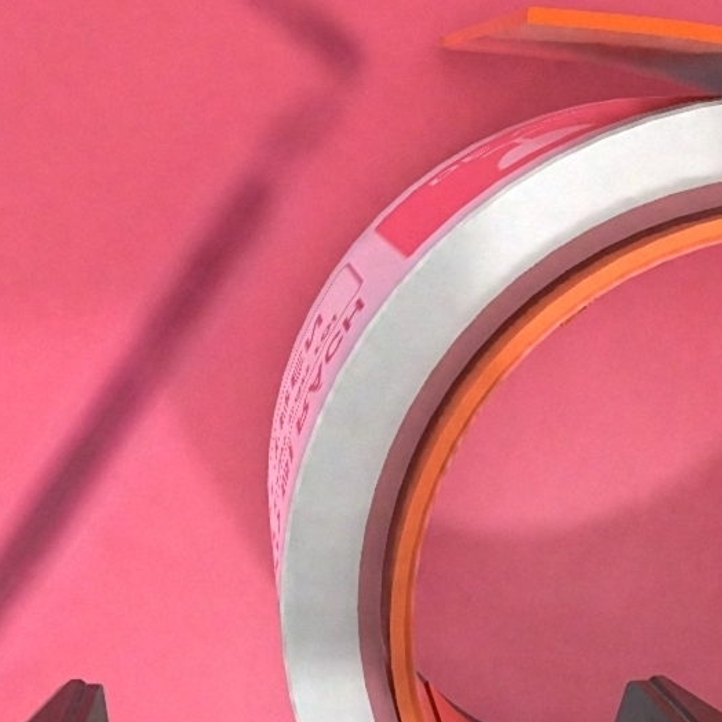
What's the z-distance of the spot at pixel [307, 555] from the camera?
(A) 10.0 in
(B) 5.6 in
B
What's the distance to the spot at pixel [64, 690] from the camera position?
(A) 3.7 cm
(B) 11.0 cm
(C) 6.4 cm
B
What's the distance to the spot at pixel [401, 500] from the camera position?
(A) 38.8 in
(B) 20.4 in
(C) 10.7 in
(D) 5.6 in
D
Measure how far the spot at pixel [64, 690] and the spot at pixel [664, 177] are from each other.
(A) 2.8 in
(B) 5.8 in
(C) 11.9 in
A
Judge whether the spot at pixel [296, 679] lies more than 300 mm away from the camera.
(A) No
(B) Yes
A
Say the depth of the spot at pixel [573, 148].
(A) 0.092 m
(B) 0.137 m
B
